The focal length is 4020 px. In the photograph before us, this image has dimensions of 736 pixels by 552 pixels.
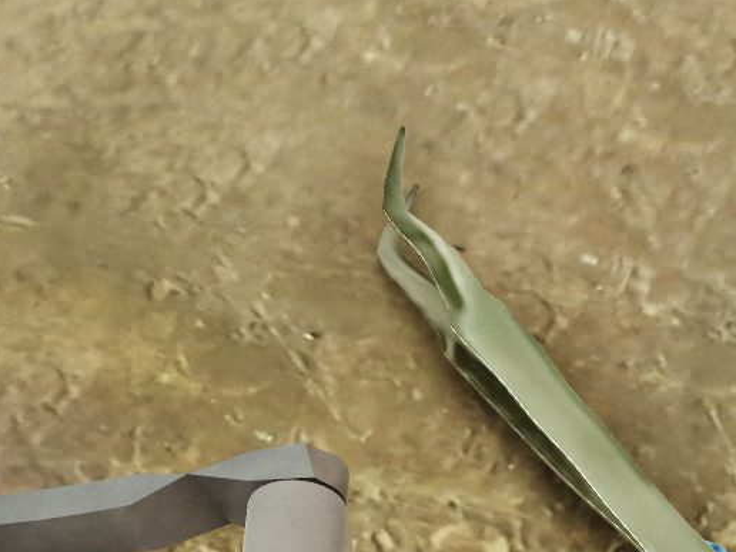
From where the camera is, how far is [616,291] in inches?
28.01

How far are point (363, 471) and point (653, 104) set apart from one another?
0.315 ft

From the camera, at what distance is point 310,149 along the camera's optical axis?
73.8cm

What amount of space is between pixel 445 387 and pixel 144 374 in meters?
0.053

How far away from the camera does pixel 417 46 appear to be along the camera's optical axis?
0.752 m

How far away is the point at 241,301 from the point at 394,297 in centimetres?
2.7

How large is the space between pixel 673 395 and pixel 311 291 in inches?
2.71

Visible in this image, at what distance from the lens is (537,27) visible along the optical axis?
752mm

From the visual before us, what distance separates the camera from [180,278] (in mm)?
722

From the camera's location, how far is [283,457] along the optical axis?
1.383ft

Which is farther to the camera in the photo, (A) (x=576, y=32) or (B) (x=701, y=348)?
(A) (x=576, y=32)

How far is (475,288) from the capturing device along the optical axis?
698 millimetres

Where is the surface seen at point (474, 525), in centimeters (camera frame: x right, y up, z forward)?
(1.8, -4.2, 68.2)

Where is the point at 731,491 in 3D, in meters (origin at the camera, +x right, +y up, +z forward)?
(0.062, -0.037, 0.682)

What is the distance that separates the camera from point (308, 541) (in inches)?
16.33
